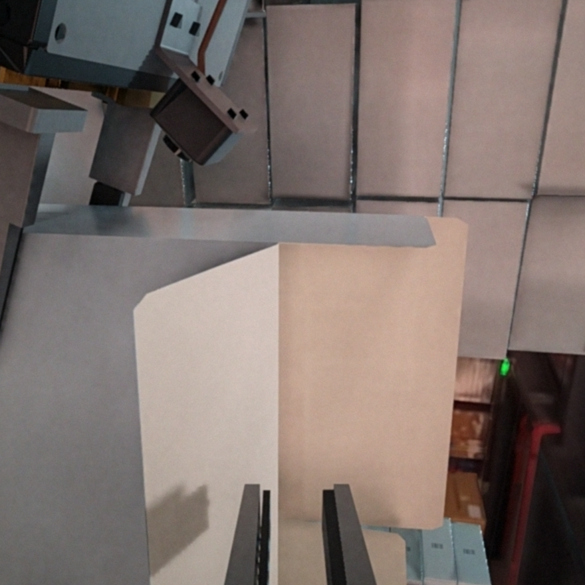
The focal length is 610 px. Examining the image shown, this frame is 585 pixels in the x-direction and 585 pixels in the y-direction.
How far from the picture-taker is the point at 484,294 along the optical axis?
1.616ft

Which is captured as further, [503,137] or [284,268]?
[503,137]

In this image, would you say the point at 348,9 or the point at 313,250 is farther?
the point at 348,9

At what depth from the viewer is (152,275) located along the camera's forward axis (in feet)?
0.606

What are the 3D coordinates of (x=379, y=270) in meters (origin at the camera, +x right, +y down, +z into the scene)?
(0.034, -0.009, 0.239)

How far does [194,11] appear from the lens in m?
0.199

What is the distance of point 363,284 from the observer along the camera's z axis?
0.792 ft

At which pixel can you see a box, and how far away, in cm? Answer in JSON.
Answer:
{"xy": [414, 32], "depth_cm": 41.2}

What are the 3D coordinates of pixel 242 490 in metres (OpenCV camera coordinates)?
(-0.014, 0.057, 0.175)

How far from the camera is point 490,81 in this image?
1.385 feet

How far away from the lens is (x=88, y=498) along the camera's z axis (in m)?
0.211

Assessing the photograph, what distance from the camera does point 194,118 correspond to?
0.629 ft

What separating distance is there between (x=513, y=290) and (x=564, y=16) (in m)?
0.200

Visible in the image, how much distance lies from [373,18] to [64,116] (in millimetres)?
313

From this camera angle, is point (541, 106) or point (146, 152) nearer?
point (146, 152)

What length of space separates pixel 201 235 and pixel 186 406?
0.060 metres

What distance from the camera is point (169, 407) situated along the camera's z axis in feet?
0.456

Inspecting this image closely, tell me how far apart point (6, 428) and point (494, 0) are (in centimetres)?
38.4
